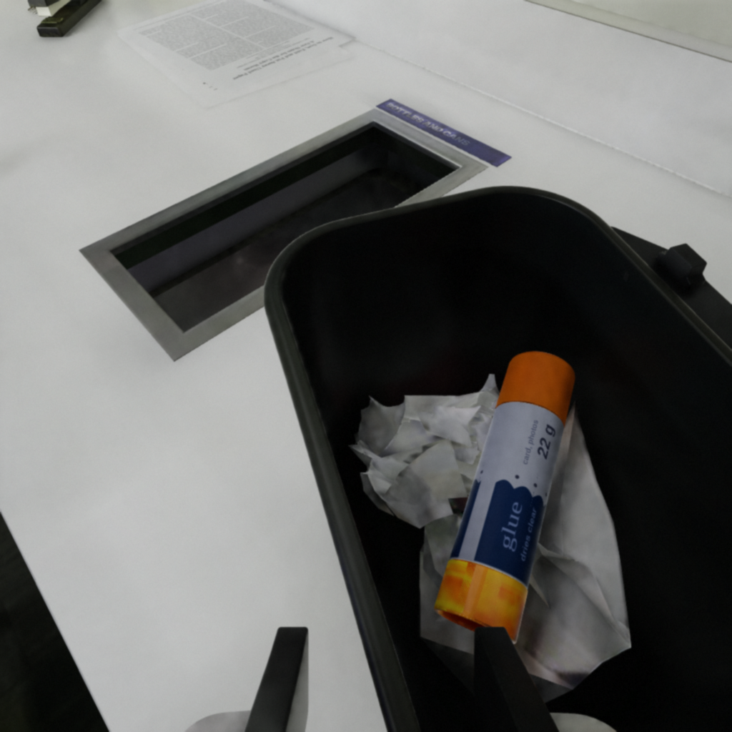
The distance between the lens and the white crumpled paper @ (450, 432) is 223 millimetres.
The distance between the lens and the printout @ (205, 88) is 607 millimetres.
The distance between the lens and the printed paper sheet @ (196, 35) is 702 millimetres.
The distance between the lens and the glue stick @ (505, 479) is 173 millimetres.
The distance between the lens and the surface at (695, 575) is 178 millimetres.
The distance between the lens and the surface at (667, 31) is 443 millimetres.
